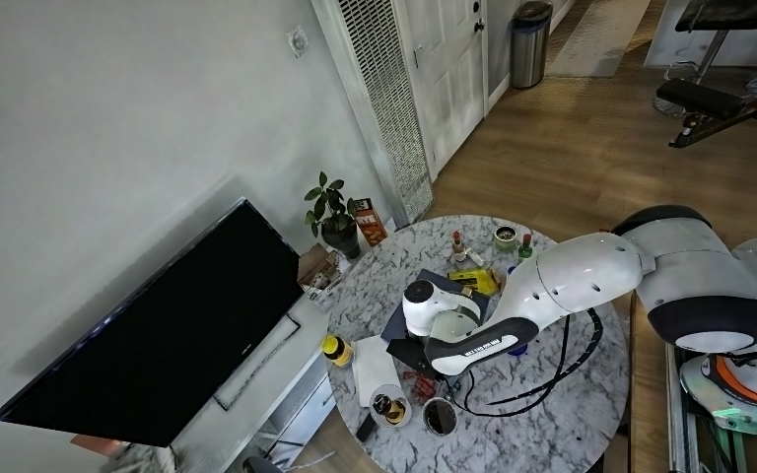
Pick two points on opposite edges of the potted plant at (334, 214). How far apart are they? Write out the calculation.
Physical size ≈ 24.0 cm
Edge pixels: (305, 217), (357, 213)
Apparent size = √((357 - 305)² + (217 - 213)²) = 52 px
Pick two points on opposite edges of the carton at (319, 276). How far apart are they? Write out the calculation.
Physical size ≈ 24.6 cm
Edge pixels: (305, 291), (341, 255)
Apparent size = √((341 - 305)² + (291 - 255)²) = 51 px
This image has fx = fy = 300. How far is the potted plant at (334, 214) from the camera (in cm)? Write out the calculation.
Distance from the camera = focal length · physical size / apparent size = 300 · 24.0 / 52 = 138.5 cm
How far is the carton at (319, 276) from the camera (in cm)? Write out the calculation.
Distance from the camera = focal length · physical size / apparent size = 300 · 24.6 / 51 = 144.7 cm
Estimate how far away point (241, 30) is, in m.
1.163
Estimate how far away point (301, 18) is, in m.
1.320
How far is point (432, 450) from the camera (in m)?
0.905
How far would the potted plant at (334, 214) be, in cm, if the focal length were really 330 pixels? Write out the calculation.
Distance from the camera = focal length · physical size / apparent size = 330 · 24.0 / 52 = 152.3 cm
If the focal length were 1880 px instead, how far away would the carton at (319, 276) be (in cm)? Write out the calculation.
Distance from the camera = focal length · physical size / apparent size = 1880 · 24.6 / 51 = 906.8 cm
